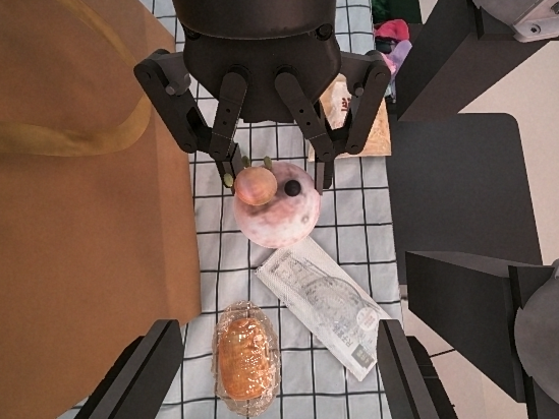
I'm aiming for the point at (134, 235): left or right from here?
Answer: Left.
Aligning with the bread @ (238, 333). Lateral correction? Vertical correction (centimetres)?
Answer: Left: 6.3 centimetres, down: 15.1 centimetres.
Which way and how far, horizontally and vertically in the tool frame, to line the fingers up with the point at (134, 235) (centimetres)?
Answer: Left: 15.2 centimetres, down: 3.3 centimetres.
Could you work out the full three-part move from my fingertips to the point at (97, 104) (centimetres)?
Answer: Left: 17.0 centimetres, up: 8.6 centimetres, forward: 14.6 centimetres.
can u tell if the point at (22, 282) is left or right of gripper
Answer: Left.
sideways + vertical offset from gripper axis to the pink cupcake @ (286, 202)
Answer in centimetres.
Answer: Left: 0.4 centimetres, up: 1.9 centimetres.
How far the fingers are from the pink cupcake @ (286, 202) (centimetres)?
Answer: 9.0 centimetres.
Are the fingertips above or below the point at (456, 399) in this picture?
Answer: Above.
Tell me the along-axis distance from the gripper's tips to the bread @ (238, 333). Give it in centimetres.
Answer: 13.0 centimetres.
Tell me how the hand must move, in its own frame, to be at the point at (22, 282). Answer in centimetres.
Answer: Left: 15.8 centimetres, down: 1.3 centimetres, forward: 4.4 centimetres.
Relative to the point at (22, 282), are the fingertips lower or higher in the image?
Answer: Lower.
